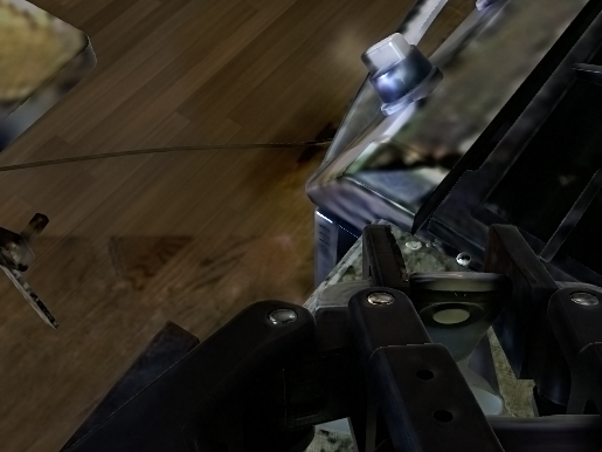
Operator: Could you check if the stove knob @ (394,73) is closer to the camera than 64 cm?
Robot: yes
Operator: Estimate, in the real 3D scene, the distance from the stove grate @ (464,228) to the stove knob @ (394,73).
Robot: 12.6 cm
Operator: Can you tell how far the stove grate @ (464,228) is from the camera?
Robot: 37.9 cm
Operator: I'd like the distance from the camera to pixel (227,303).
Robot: 137.4 cm
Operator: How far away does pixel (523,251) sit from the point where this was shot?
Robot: 14.4 cm
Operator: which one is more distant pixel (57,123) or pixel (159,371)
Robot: pixel (57,123)
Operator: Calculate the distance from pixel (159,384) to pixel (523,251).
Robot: 8.7 cm
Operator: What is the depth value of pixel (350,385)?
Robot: 11.8 cm
